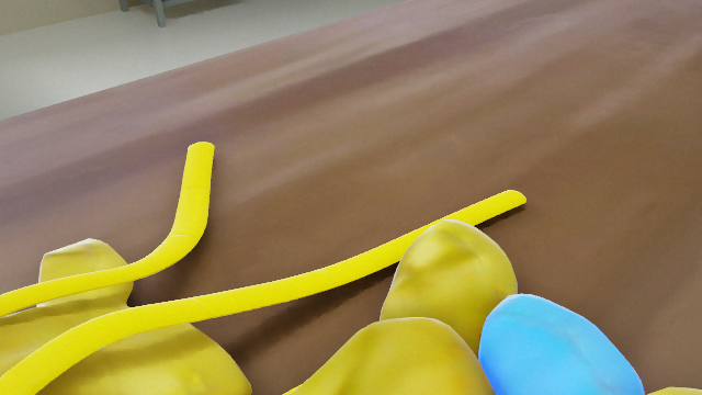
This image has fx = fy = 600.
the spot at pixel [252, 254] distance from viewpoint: 20 cm
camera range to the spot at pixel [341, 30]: 39 cm
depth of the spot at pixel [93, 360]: 13 cm
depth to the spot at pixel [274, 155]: 25 cm
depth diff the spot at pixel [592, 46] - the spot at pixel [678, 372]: 20 cm
